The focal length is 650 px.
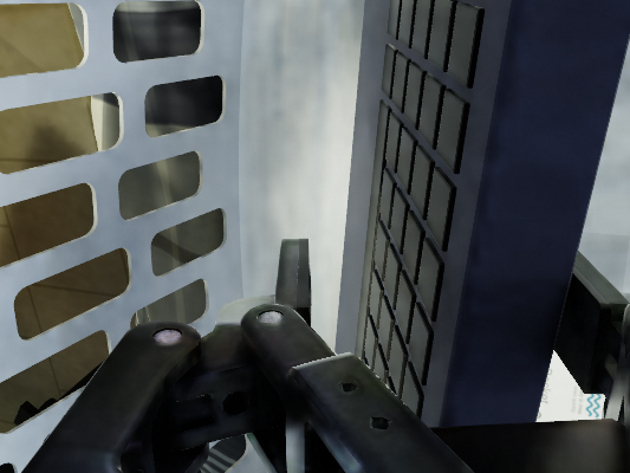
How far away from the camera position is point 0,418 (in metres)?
1.83

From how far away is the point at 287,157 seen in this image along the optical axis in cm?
33.3

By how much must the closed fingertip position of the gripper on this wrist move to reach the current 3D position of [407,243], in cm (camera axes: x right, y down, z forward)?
(-0.1, -0.6, 1.4)

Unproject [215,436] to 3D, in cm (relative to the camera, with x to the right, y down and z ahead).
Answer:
(-1.8, 3.7, 12.0)

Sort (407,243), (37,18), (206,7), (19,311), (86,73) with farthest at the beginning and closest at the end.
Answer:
(19,311), (37,18), (206,7), (86,73), (407,243)

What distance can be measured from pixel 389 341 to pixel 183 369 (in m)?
0.11

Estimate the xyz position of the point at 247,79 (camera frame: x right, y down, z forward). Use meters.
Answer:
(-0.032, -0.075, 0.314)

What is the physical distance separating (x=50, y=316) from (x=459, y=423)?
1.56 metres

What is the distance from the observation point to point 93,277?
144.5 cm

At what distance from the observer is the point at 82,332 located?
26.9 centimetres

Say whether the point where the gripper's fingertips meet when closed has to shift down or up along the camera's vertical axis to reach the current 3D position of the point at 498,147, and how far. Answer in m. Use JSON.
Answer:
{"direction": "up", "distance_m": 0.025}

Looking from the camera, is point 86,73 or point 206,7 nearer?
point 86,73

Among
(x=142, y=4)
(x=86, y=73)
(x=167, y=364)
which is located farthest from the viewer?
(x=142, y=4)

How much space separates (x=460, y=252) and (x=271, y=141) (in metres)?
0.20

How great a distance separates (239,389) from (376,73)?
0.16 m

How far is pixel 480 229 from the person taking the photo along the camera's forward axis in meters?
0.13

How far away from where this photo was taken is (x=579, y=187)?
0.13 metres

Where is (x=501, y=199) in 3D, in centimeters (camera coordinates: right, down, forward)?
(3.7, -0.7, 13.1)

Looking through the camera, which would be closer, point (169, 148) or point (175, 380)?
point (175, 380)

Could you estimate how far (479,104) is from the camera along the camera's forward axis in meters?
0.13

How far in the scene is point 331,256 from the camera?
1.113 ft

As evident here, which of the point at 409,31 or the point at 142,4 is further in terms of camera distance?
the point at 142,4

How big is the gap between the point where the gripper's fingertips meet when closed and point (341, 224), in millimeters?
160

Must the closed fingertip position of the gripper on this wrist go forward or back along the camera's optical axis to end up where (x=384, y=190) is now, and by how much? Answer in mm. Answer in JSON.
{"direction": "forward", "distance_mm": 46}

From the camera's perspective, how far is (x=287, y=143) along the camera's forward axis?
331 mm
